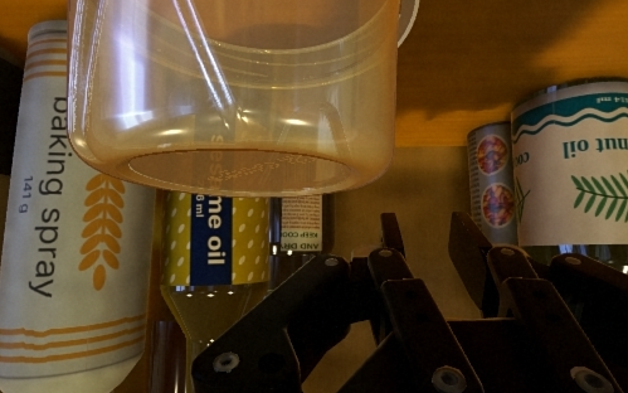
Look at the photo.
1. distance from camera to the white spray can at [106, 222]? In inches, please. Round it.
~6 inches
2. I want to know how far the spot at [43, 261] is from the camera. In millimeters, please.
~153 millimeters
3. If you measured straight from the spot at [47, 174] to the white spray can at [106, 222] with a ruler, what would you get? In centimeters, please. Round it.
~3 centimeters
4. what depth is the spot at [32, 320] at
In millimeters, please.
~150 millimeters
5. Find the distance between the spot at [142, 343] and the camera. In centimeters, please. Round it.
~18 centimeters
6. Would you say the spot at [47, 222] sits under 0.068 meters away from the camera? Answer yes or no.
no
